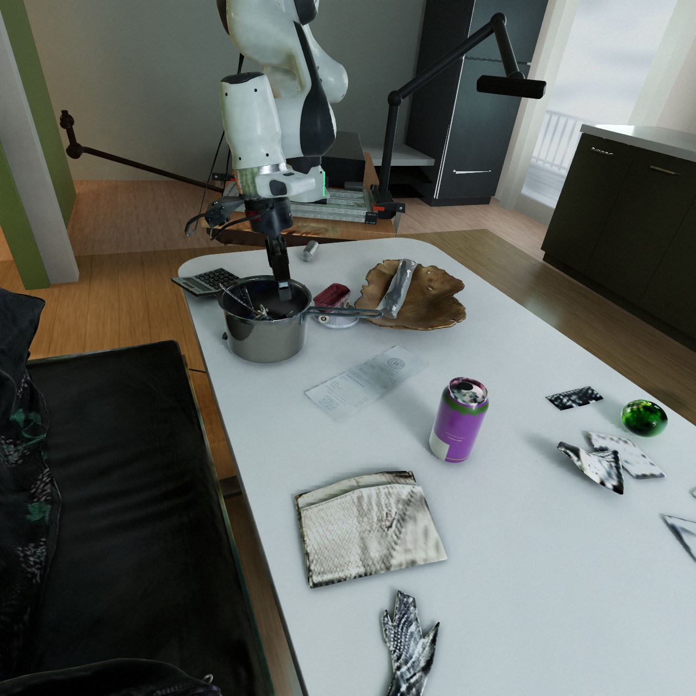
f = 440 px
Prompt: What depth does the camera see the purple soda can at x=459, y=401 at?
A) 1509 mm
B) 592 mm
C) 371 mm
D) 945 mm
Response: B) 592 mm

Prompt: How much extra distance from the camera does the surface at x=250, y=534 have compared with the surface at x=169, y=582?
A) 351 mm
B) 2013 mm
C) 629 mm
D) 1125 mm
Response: C) 629 mm

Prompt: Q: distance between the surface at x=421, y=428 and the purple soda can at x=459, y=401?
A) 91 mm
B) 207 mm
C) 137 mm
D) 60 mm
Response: C) 137 mm

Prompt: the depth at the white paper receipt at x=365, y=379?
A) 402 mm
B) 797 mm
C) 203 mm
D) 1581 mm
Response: B) 797 mm

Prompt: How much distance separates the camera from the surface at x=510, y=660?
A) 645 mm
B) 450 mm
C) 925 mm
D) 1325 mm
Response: B) 450 mm

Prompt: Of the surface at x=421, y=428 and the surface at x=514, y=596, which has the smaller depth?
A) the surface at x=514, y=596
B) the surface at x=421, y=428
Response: A) the surface at x=514, y=596

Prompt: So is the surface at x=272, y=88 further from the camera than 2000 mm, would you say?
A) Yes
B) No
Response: B) No

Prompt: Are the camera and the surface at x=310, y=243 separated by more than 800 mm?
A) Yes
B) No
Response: A) Yes

